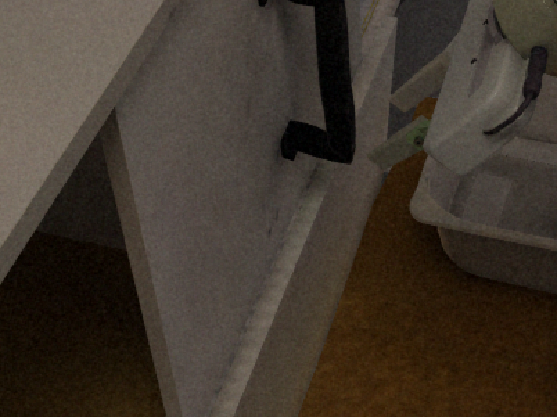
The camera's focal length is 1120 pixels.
The surface at [304, 414] lies at a distance from the surface at [144, 115] of about 58.2 cm.
Between the surface at [542, 169] and the surface at [478, 68], the lens is nearest to the surface at [478, 68].
In camera coordinates, the surface at [304, 414] has a depth of 118.4 cm.
